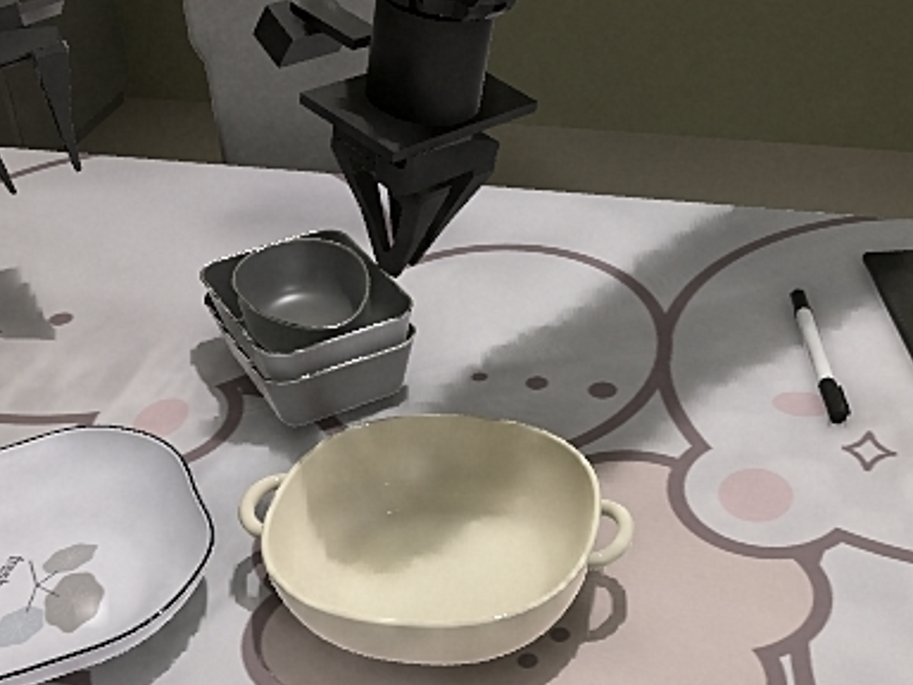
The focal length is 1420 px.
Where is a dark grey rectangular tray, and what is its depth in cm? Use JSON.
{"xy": [322, 403], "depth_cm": 86.4}
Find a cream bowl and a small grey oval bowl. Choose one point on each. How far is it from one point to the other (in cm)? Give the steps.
Cream bowl: at (469, 572), depth ≈ 75.7 cm
Small grey oval bowl: at (288, 284), depth ≈ 94.3 cm
Difference in the image plane ≈ 21.1 cm
Depth difference = 94.3 − 75.7 = 18.6 cm
Total distance = √(difference in the image plane² + depth difference²) = √(21.1² + 18.6²) = 28.1 cm
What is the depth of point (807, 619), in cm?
72.5
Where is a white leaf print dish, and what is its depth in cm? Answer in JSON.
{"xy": [55, 564], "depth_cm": 77.2}
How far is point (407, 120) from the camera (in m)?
0.678
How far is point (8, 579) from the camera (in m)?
0.763
